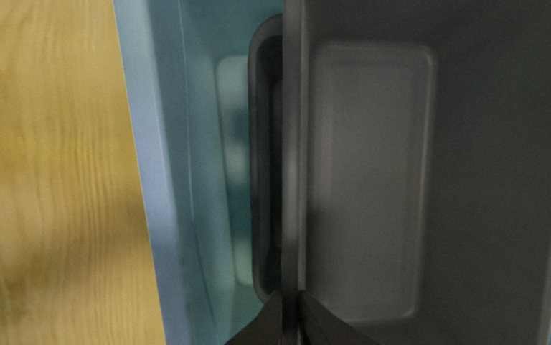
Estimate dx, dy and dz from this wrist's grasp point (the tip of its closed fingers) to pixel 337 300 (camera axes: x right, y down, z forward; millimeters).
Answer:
(37, 30, 57)

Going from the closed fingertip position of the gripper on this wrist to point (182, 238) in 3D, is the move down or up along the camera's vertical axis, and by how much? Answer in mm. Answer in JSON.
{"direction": "up", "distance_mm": 29}

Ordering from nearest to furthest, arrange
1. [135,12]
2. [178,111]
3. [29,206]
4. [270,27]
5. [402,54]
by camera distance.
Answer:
[135,12]
[178,111]
[402,54]
[270,27]
[29,206]

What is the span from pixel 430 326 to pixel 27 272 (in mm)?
384

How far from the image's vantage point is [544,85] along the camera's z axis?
104 mm

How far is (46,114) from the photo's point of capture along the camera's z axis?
9.06 inches

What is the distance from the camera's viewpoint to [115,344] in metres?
0.271

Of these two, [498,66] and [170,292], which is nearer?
[170,292]

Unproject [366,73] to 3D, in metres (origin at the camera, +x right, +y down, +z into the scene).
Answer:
(0.057, -0.062, 0.144)

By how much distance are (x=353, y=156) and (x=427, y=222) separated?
70 millimetres

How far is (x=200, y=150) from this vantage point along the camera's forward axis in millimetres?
143

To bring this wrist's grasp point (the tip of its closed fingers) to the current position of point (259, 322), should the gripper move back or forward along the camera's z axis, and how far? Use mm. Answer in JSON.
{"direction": "back", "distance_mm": 38}

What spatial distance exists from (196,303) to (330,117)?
0.127m

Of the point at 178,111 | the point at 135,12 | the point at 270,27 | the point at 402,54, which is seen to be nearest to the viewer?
the point at 135,12

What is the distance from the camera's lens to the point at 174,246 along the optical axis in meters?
0.094

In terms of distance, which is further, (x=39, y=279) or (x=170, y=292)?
(x=39, y=279)

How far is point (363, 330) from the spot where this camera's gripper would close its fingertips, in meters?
0.094

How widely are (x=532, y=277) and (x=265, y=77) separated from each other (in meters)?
0.216

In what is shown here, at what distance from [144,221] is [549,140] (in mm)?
319

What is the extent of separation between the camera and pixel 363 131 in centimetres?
14.7

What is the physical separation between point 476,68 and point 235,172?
21.3 cm

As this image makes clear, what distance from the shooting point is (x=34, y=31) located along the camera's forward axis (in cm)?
22.0

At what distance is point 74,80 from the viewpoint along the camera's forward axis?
230mm

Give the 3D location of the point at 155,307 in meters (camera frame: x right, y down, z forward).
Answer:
(-0.142, 0.160, 0.271)

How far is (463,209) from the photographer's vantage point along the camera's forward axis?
0.136 metres

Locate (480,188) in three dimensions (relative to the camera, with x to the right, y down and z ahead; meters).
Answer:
(0.115, 0.009, 0.128)

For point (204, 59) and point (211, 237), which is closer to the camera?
point (211, 237)
